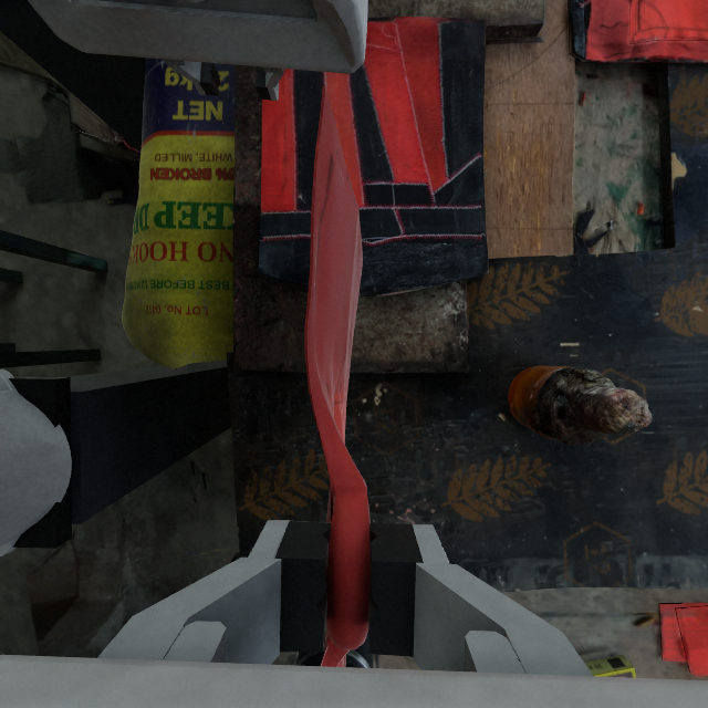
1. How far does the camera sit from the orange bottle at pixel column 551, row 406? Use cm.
~27.3cm
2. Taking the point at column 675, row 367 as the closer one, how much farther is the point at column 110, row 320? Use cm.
~78.3cm
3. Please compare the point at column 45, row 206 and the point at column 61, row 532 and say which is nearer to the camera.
The point at column 61, row 532
